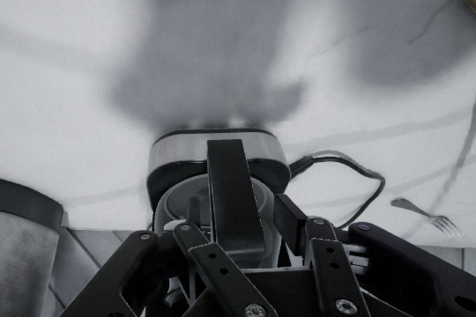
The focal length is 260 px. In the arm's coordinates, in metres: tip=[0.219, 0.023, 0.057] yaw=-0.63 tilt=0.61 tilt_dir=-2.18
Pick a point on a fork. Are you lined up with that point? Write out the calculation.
Fork: pixel (412, 207)
Spot straight below the gripper: (230, 175)
Gap right in the image: about 0.320 m
Gap up in the image: about -0.201 m
Image right, in the arm's axes = (cos(yaw), sin(yaw)) = (cos(-0.63), sin(-0.63)) = (0.808, -0.589)
Image up, in the arm's axes = (-sin(yaw), cos(yaw)) = (0.589, 0.808)
Move = gap right * image right + gap up * image up = 0.320 * (0.808, -0.589) + (-0.201) * (0.589, 0.808) = (0.140, -0.351) m
Target = tip + move = (0.219, 0.023) + (0.140, -0.351) = (0.359, -0.328) m
Distance to move = sqrt(0.140^2 + (-0.351)^2) = 0.378 m
Lined up (within 0.02 m)? 0.378 >= 0.02, so no
